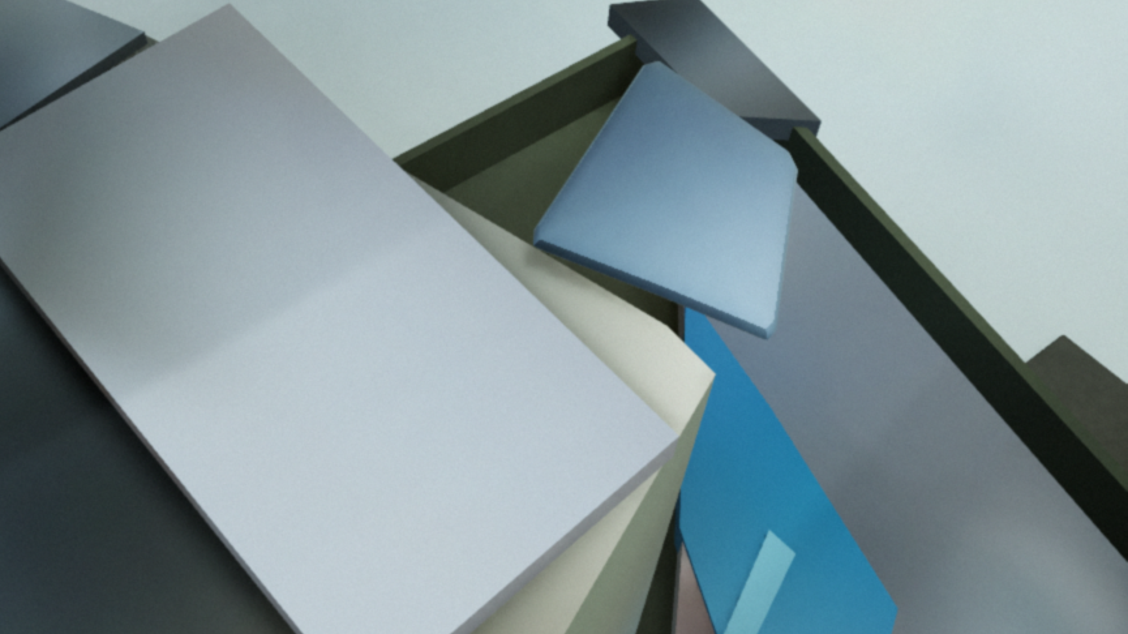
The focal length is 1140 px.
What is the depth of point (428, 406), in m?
0.219
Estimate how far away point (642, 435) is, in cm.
21.5
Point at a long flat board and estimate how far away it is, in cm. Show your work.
Location: (235, 362)
Endpoints: (147, 448), (444, 210)
Span in pixels = sqrt((444 - 147)^2 + (448 - 210)^2) = 381 px
Physical span: about 8.0 cm
Depth = focal length * physical span / span in pixels = 1140 * 8.0 / 381 = 23.9 cm
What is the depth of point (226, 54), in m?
0.279
